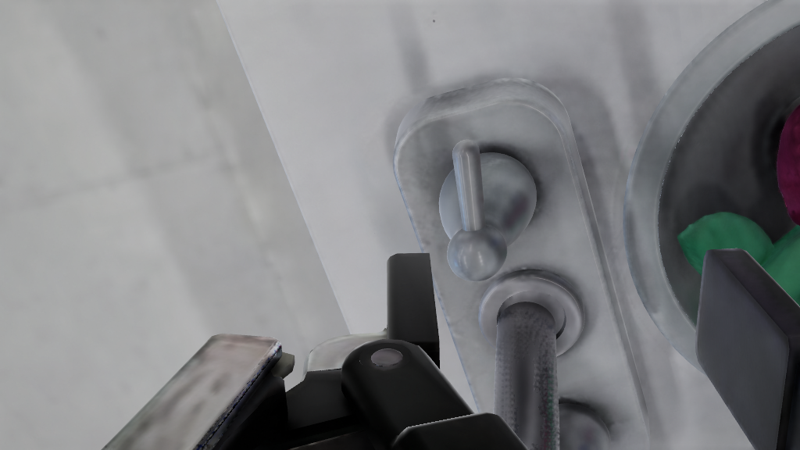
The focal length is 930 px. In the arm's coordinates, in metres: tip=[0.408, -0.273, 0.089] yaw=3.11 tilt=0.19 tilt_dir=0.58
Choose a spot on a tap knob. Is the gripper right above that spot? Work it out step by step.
Tap knob: pixel (497, 210)
Spot straight below the gripper: (558, 65)
Gap right in the picture ≈ -0.016 m
Gap up in the picture ≈ -0.029 m
Picture right, in the arm's axes = (cos(yaw), sin(yaw)) = (cos(3.11), sin(3.11)) = (-1.000, 0.032)
Picture up, in the arm's axes = (-sin(yaw), cos(yaw)) = (-0.032, -1.000)
Move = gap right * picture right + gap up * picture up = -0.016 * (-1.000, 0.032) + (-0.029) * (-0.032, -1.000) = (0.017, 0.028) m
Goal = tip + move = (0.408, -0.273) + (0.017, 0.028) = (0.425, -0.245) m
Length of the move = sqrt(0.017^2 + 0.028^2) = 0.033 m
Lined up (within 0.02 m)? 0.033 >= 0.02, so no
